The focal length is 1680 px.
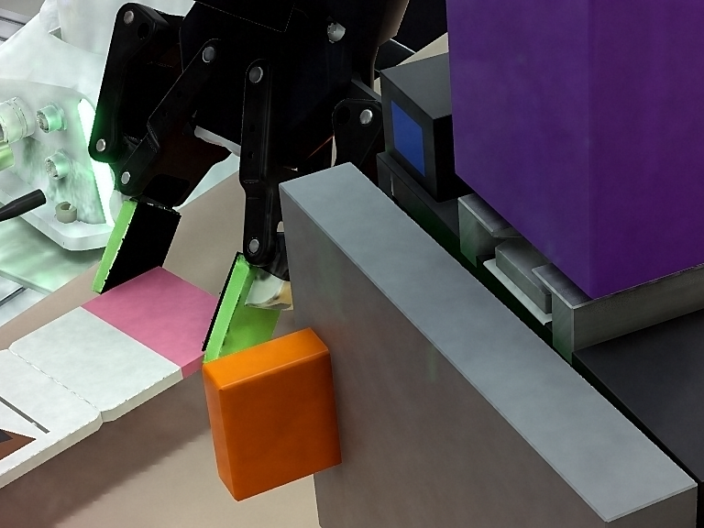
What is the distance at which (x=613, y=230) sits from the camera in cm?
24.6

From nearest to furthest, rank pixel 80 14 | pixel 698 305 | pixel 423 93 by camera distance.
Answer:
pixel 698 305 → pixel 423 93 → pixel 80 14

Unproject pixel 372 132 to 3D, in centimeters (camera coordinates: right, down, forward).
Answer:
(0.6, -4.1, 52.6)

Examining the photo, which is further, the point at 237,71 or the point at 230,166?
the point at 230,166

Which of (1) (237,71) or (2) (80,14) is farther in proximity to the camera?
(2) (80,14)

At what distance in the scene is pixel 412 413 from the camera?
11.14 inches

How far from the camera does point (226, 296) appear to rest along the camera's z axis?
0.56 meters

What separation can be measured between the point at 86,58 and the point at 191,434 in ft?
1.21

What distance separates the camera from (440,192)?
11.81 inches

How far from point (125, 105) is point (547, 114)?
380 mm

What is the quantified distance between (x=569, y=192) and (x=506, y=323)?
2.9 centimetres

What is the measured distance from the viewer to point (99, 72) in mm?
893

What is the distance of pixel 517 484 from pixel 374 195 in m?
0.07

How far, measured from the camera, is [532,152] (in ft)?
0.84

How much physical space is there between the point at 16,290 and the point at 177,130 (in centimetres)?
37.0

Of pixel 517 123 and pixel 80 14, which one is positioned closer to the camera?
pixel 517 123

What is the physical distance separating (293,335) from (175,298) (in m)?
0.28

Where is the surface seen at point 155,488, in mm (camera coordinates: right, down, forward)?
(-66, 75, 559)

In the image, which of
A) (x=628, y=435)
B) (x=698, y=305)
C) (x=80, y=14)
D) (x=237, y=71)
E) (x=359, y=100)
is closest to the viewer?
(x=628, y=435)

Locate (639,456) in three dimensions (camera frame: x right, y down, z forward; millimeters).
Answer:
(41, 27, 237)

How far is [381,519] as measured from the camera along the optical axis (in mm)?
316

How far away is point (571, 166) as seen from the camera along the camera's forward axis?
0.24 m

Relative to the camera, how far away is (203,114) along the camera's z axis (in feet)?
1.90
